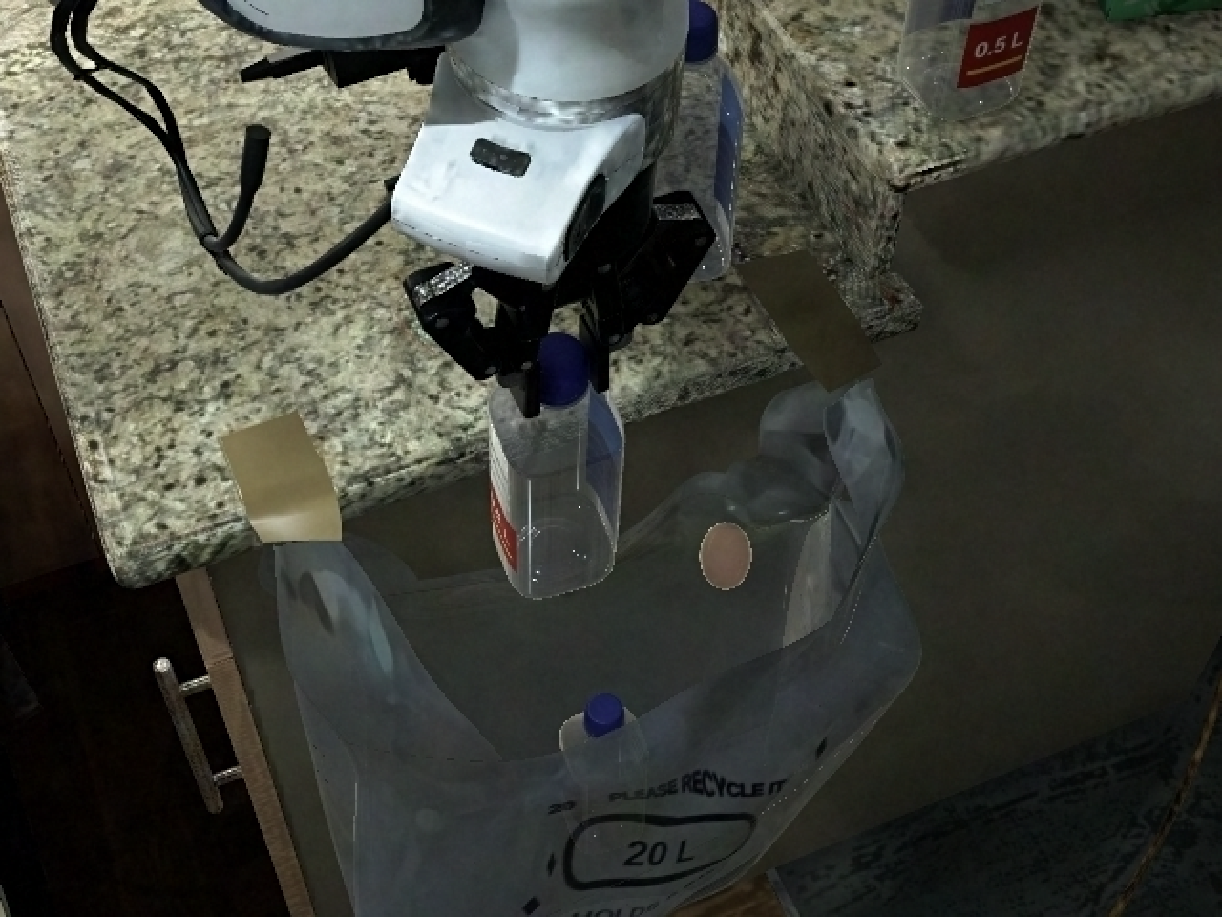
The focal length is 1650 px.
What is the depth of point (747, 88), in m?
1.109
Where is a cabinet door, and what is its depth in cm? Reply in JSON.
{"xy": [256, 765], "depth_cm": 114.8}
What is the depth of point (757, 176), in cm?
108.8
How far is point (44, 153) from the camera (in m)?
1.094
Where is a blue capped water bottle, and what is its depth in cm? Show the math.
Pixel: (550, 526)
Edge pixels: (490, 492), (622, 488)
Size in the image = √((622 - 490)² + (492 - 488)²) = 132 px
Actual size ≈ 7.1 cm
Depth = focal length · actual size / size in the image = 1650 · 7.1 / 132 = 88.8 cm
